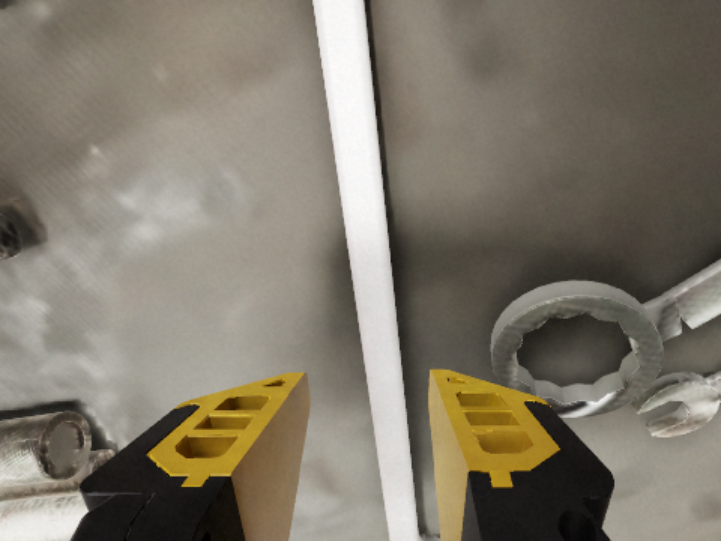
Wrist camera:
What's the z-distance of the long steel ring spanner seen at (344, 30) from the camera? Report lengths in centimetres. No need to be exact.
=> about 15 cm
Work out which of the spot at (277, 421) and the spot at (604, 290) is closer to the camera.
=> the spot at (277, 421)
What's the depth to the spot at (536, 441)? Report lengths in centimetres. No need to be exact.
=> about 10 cm
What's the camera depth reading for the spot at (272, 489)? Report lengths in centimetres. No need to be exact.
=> about 12 cm
